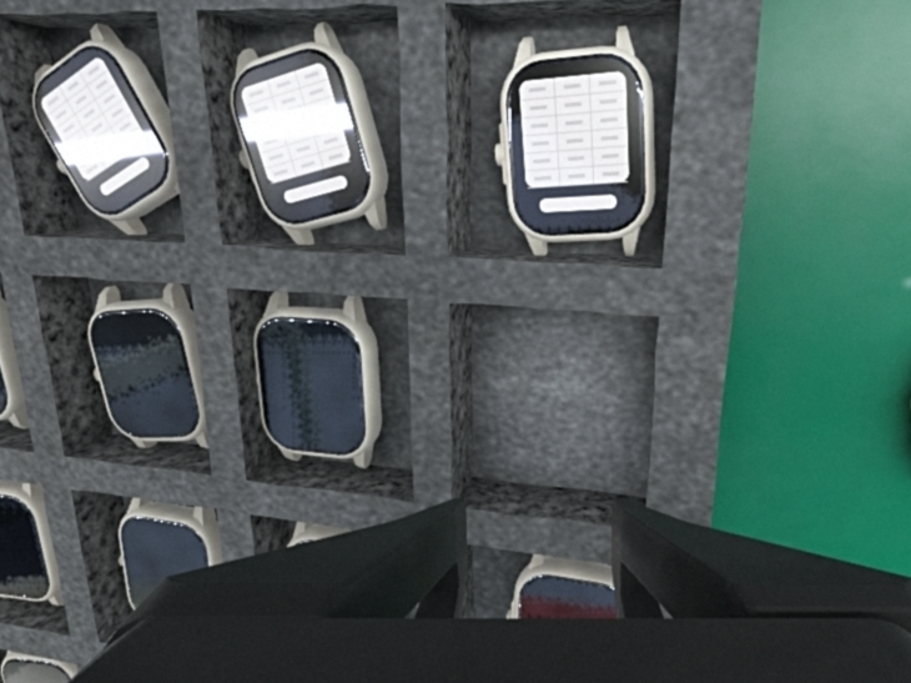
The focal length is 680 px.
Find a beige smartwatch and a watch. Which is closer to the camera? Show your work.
Beige smartwatch: pixel (315, 376), depth ≈ 20.7 cm
Watch: pixel (562, 113), depth ≈ 17.1 cm
Compare the depths: 17.1 < 20.7
Closer: watch
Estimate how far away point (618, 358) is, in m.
0.20
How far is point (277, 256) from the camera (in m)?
0.19
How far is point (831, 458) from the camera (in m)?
0.25
